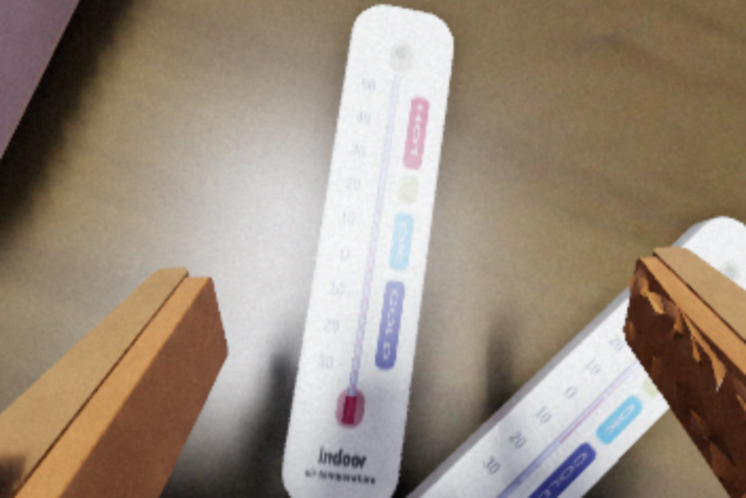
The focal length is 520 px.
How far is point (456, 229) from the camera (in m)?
0.159
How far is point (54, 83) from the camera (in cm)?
15.1
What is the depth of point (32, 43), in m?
0.137
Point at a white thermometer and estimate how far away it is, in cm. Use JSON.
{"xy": [354, 361], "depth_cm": 14.1}
